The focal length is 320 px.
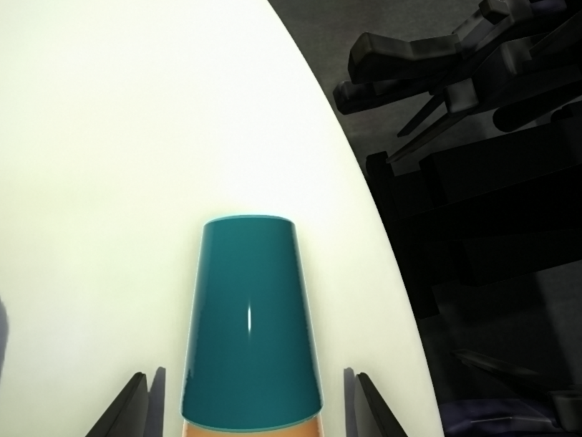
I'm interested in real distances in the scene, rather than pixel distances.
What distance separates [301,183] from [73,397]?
113mm

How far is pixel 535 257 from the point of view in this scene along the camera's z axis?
1022 millimetres

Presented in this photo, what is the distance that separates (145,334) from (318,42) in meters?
1.42

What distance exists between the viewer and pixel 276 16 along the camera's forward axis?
134 mm

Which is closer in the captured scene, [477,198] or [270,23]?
[270,23]

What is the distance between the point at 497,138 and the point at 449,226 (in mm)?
491

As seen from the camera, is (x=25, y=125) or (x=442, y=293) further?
(x=442, y=293)

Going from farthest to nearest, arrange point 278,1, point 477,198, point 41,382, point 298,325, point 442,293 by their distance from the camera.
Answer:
point 278,1 → point 442,293 → point 477,198 → point 41,382 → point 298,325

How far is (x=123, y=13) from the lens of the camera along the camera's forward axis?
12.8 cm

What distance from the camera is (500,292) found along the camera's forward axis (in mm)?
1211

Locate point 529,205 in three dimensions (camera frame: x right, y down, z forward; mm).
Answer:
(376, -21, 538)

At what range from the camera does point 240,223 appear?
8.9 cm

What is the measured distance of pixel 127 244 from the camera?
117 millimetres

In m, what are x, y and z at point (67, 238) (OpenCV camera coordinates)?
(-0.086, 0.008, 0.116)

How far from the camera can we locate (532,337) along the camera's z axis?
1199 millimetres

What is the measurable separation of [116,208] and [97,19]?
0.08 metres

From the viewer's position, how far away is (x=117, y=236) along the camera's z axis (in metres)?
0.12
